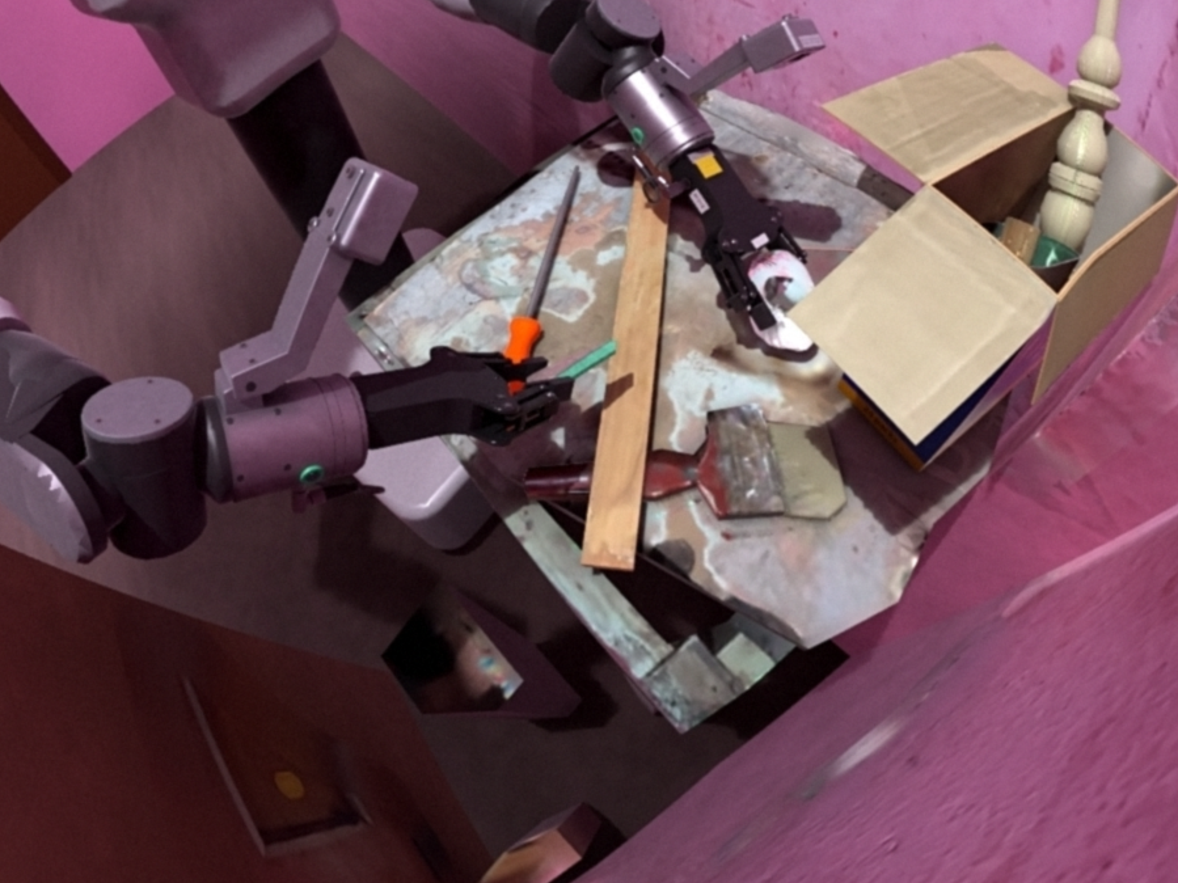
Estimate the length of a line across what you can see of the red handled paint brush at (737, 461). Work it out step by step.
Actual size ~ 15.0 cm
Edge pixels: (644, 462), (837, 460)
Size in pixels = sqrt((837 - 644)**2 + (462 - 460)**2) = 193 px
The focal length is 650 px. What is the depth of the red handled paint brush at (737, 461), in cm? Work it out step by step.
Depth = focal length * actual size / size in pixels = 650 * 15.0 / 193 = 50.5 cm
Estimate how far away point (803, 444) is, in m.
0.482
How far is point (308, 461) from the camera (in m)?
0.310
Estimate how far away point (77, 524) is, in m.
0.220
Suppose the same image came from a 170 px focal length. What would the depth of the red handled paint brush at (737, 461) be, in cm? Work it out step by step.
Depth = focal length * actual size / size in pixels = 170 * 15.0 / 193 = 13.2 cm
